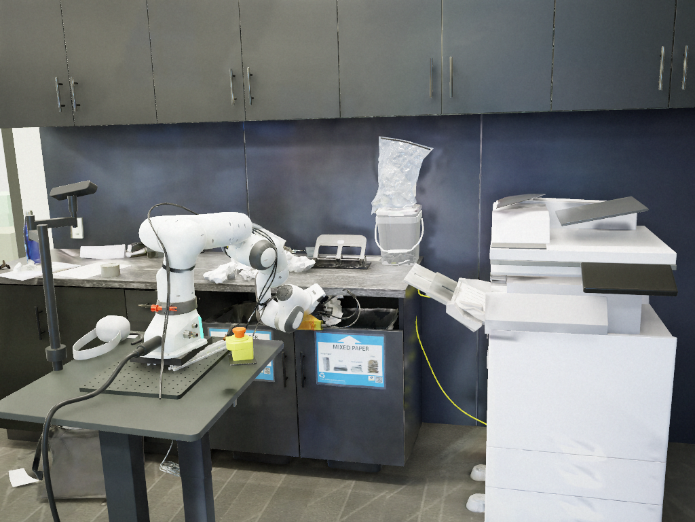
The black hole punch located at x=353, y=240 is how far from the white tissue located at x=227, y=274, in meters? Straight line: 0.60 metres.
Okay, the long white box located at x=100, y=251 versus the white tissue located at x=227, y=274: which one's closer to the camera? I'd say the white tissue.
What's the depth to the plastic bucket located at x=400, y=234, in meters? It's 2.94 metres away.
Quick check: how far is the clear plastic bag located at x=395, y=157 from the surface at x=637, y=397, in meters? It comes to 1.43 metres.
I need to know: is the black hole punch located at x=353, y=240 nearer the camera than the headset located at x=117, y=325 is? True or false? False.
